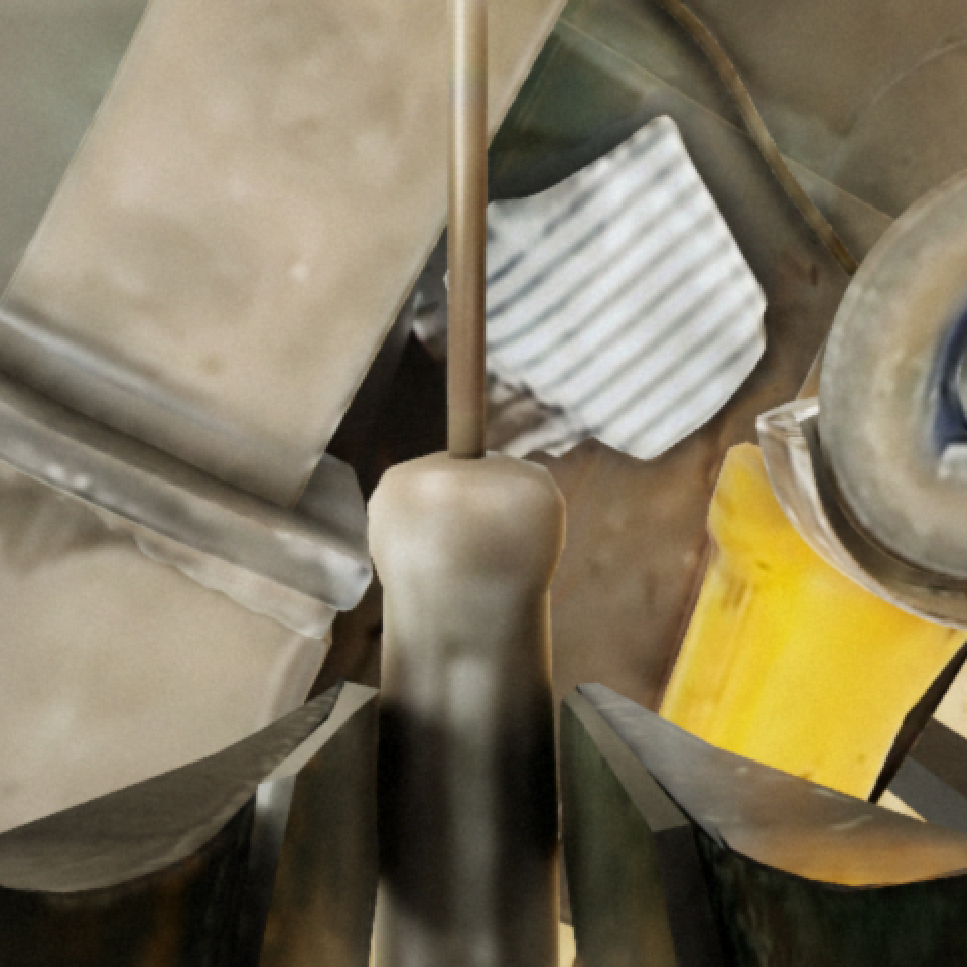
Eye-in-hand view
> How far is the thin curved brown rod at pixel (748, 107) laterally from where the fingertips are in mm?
right by 83 millimetres
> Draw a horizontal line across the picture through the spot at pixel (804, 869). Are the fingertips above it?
yes
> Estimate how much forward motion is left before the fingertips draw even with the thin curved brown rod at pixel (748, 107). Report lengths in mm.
approximately 226 millimetres
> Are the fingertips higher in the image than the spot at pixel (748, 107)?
no
